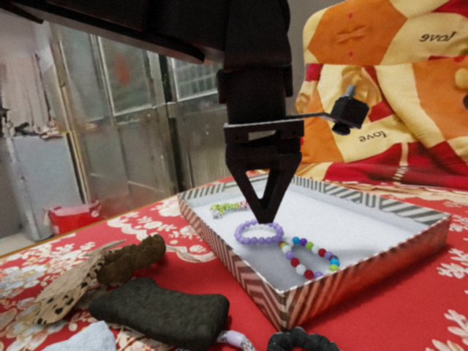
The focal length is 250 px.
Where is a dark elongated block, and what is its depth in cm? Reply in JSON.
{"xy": [203, 320], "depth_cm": 17.7}
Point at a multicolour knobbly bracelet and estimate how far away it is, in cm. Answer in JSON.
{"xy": [219, 213], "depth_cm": 42.7}
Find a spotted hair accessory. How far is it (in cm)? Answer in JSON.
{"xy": [64, 289], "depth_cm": 22.8}
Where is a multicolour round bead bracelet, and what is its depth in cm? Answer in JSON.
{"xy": [287, 248], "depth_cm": 26.9}
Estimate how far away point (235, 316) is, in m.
0.214
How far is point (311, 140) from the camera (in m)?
0.680
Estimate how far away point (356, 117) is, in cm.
23.2
